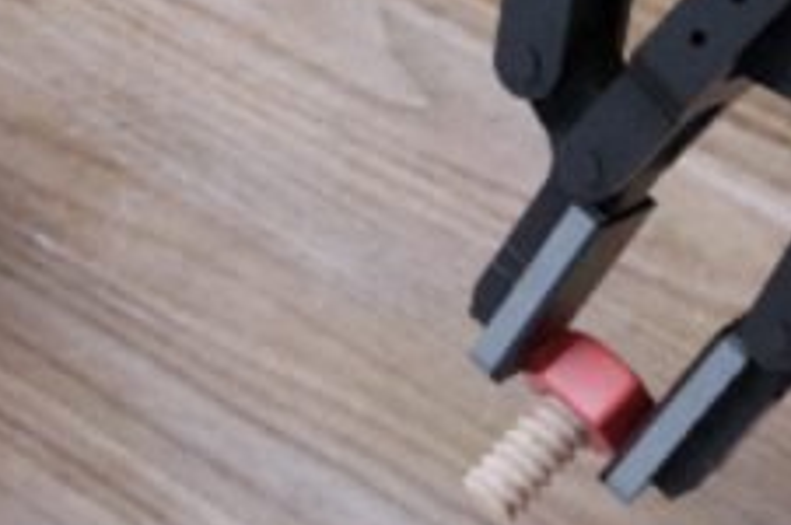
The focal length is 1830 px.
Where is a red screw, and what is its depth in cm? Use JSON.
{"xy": [593, 397], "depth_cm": 31.0}
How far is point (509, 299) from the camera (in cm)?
30.5
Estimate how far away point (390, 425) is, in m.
0.415
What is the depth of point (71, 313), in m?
0.431
